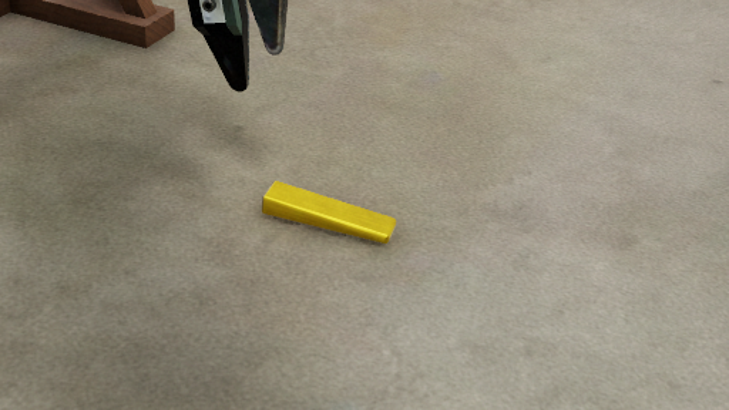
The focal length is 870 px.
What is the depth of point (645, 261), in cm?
43.7
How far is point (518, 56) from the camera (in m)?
0.631
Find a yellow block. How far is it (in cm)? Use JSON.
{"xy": [372, 229], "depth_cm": 42.3}
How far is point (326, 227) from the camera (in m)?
0.428
